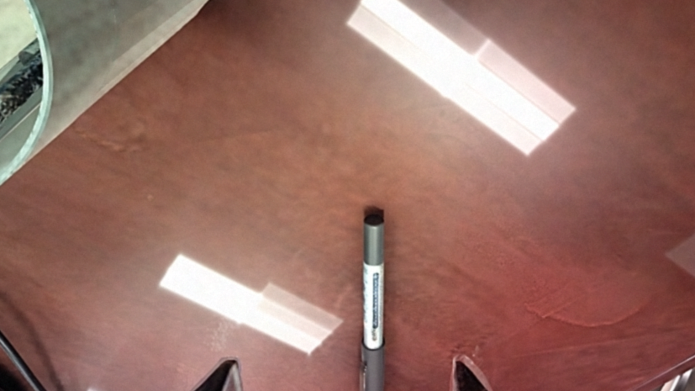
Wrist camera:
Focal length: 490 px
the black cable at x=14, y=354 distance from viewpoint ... 260 millimeters
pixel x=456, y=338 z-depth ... 253 millimeters
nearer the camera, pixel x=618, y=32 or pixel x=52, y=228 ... Pixel x=618, y=32
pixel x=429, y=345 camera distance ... 258 millimeters
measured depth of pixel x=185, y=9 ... 133 millimeters
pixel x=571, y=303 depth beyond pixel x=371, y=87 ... 53 millimeters
